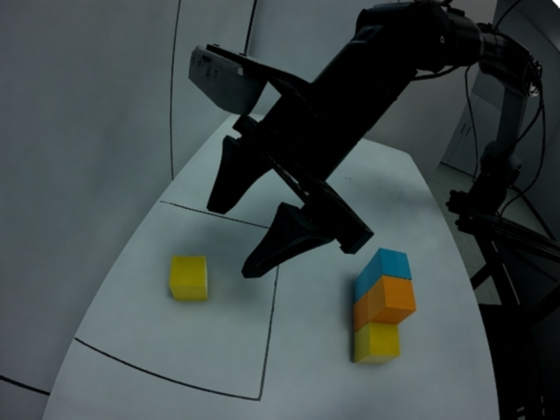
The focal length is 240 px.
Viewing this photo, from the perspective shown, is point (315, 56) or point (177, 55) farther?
point (315, 56)

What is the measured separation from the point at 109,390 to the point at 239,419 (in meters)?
0.140

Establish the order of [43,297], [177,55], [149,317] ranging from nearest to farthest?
1. [43,297]
2. [149,317]
3. [177,55]

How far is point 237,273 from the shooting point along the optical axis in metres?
0.308

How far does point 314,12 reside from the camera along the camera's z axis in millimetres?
507

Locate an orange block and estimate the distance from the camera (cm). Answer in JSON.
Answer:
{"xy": [399, 293], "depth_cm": 22.9}

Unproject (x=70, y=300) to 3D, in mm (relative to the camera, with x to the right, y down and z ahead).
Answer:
(-231, 100, 184)

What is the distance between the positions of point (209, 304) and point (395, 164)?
613mm

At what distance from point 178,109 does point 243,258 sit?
262 millimetres

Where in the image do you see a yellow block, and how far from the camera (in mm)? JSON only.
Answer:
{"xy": [370, 338], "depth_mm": 227}

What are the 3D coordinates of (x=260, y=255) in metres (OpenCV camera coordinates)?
(-0.014, 0.032, 0.169)

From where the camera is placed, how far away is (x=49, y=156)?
0.133 metres

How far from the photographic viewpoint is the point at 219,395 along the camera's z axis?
19.1 cm

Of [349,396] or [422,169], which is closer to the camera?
[349,396]

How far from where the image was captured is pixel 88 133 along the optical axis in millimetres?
175

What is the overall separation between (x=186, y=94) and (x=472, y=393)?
65.8cm

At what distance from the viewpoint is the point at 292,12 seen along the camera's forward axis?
51.2 centimetres

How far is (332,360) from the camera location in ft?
0.787

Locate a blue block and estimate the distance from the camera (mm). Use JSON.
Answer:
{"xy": [359, 283], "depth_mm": 309}

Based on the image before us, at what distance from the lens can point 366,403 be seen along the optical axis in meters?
0.201
